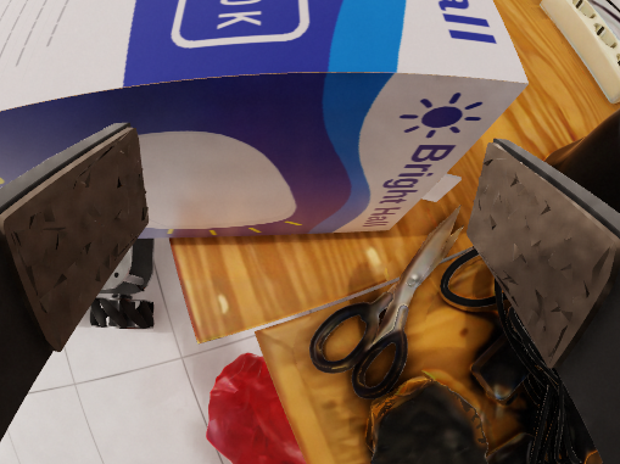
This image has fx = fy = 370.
In the gripper's own coordinates, how far up or down is the black power adapter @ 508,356 from its approach axis? I need it in m. Tell me briefly. Answer: You need 0.154 m down.
I'm aiming for the cream power strip @ 592,44: left or right from here? Tell me briefly. Answer: Right.
gripper-frame offset to the scissors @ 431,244? I need it in m. Use a full sentence. Answer: Travel 0.088 m to the right, 0.103 m down and 0.136 m forward.
pointing at point 21,88: required horizontal and vertical move
I need it in m. Use a full sentence. Answer: 0.089 m to the left and 0.025 m up should do it.
What's the lateral misalignment of the black power adapter relative to the jaws? I need it in m. Tell me briefly. Answer: 0.139 m to the right or so.
From the fingertips, how far forward (along the gripper axis) is the cream power strip @ 592,44? I need it in m. Tell me briefly. Answer: 0.276 m forward.
